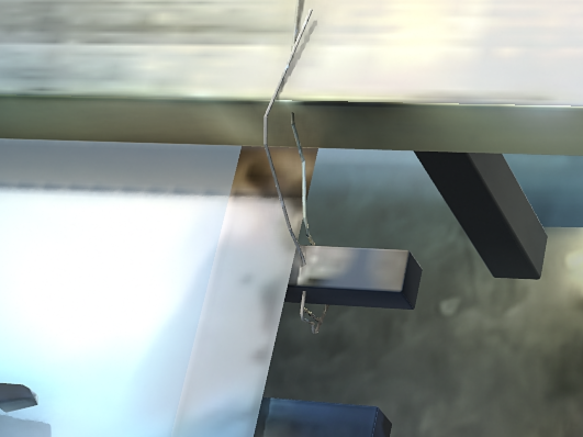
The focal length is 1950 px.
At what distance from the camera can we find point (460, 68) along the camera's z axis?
22.04 inches

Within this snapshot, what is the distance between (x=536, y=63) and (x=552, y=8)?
0.018 metres

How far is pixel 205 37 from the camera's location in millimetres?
596

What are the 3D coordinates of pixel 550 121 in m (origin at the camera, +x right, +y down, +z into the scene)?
(0.073, -0.027, 0.551)

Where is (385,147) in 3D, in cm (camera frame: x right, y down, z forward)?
(2.8, -2.1, 58.7)

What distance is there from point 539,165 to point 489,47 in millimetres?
626

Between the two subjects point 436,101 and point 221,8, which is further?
point 221,8

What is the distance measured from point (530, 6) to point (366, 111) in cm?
5.6

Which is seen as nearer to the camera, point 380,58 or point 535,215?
point 380,58

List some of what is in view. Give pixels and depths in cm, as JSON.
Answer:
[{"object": "thin wire", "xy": [288, 223], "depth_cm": 58.4}]

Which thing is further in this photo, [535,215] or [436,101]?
[535,215]

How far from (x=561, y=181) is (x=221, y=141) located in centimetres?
59.0

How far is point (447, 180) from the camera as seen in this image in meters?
1.048

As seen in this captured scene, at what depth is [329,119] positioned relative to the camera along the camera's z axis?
579 mm

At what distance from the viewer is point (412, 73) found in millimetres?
565

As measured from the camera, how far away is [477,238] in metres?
1.111

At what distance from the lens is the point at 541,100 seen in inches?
21.50

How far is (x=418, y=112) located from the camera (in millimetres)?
564
